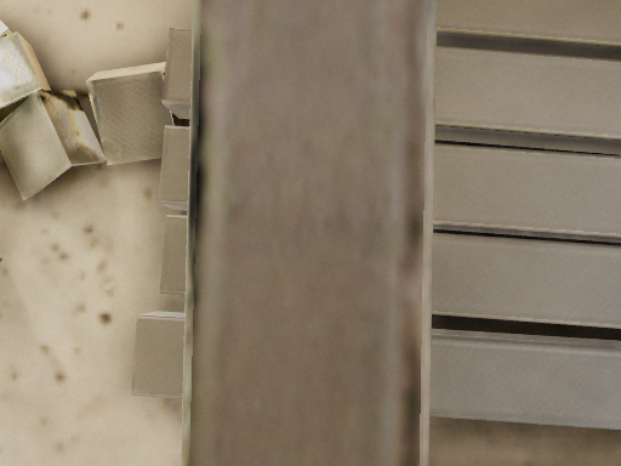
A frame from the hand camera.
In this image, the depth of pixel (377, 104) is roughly 6.6 cm.
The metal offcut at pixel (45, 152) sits 22.2 cm from the camera.
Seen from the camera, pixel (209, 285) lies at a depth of 6.6 cm.
